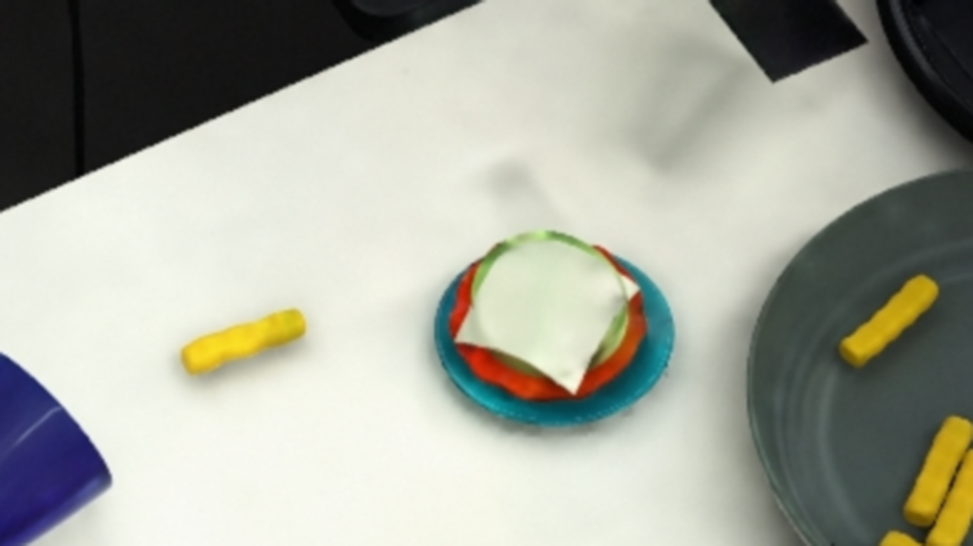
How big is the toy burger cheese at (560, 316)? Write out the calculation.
True span ≈ 5.7 cm
Edges: (484, 278), (603, 338)
Span in the image = √((603 − 484)² + (338 − 278)²) = 133 px
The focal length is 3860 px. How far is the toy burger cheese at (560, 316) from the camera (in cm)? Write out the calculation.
Distance from the camera = focal length × true span / span in the image = 3860 × 5.7 / 133 = 165.4 cm
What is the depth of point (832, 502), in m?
1.588
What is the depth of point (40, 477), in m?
1.552
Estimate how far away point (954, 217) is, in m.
1.653
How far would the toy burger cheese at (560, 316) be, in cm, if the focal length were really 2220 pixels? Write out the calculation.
Distance from the camera = focal length × true span / span in the image = 2220 × 5.7 / 133 = 95.1 cm
